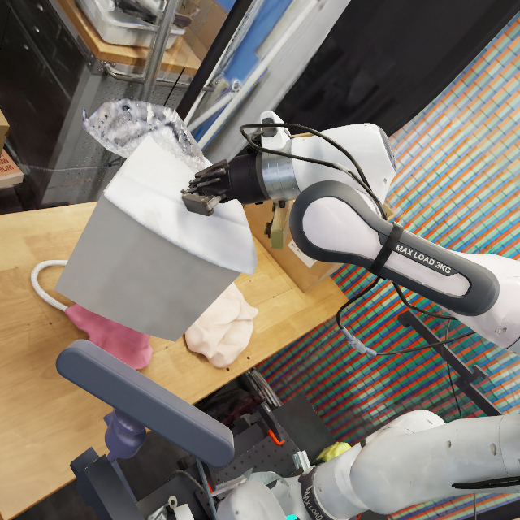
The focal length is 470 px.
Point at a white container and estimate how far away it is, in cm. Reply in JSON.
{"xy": [159, 282], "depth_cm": 80.4}
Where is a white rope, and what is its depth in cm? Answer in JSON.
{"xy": [32, 275], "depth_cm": 102.2}
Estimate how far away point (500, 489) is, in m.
0.698
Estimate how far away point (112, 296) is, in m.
0.844
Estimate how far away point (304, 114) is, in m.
1.828
